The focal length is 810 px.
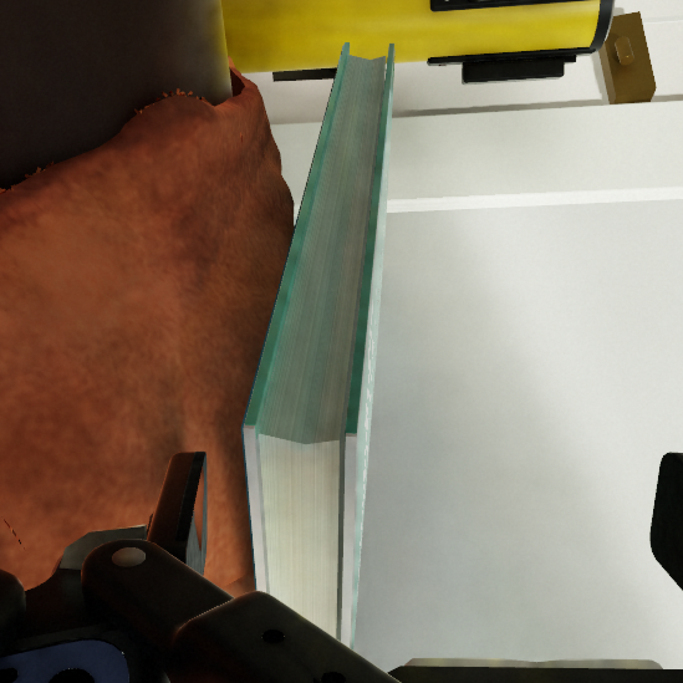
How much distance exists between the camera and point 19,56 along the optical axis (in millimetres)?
169

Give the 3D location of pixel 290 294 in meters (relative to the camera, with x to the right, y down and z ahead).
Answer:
(-0.012, -0.011, 0.185)

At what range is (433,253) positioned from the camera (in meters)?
0.95

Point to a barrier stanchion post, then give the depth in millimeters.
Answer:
(457, 9), 513 millimeters

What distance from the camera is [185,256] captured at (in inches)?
7.76

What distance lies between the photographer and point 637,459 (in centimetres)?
84.7

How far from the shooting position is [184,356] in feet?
0.59

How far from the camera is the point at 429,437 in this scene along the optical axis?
0.87 meters

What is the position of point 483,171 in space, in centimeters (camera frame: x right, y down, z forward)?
(16.3, -19.9, 96.7)

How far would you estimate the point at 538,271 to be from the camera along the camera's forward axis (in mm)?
938

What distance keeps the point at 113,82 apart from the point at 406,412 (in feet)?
2.34

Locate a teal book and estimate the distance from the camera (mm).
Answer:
(325,315), 185 mm

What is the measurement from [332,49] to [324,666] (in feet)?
1.65

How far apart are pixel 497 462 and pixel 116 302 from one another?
2.387 feet

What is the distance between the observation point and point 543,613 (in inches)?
31.13
